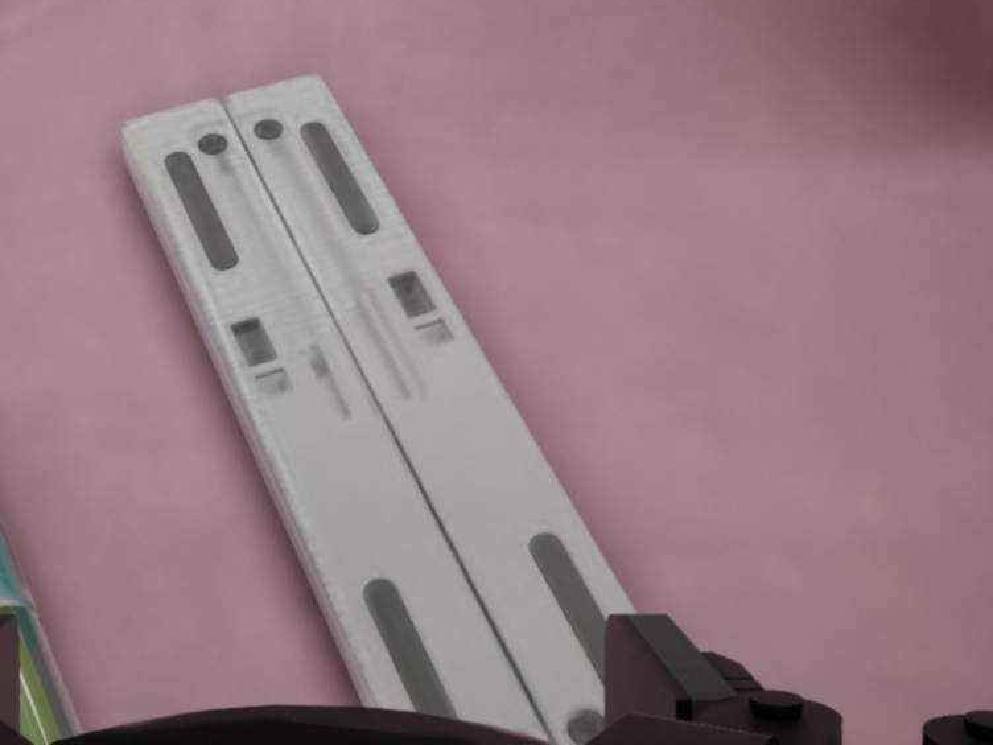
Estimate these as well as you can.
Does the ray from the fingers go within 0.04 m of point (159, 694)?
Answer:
no
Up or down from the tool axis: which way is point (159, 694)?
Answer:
down
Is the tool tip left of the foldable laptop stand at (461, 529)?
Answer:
yes
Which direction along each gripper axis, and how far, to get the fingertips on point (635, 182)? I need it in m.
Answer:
0.091 to the right / 0.067 up / 0.255 forward
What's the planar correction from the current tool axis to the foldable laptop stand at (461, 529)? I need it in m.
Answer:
0.033 to the right / 0.012 down
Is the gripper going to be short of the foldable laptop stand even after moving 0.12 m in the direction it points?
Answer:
yes
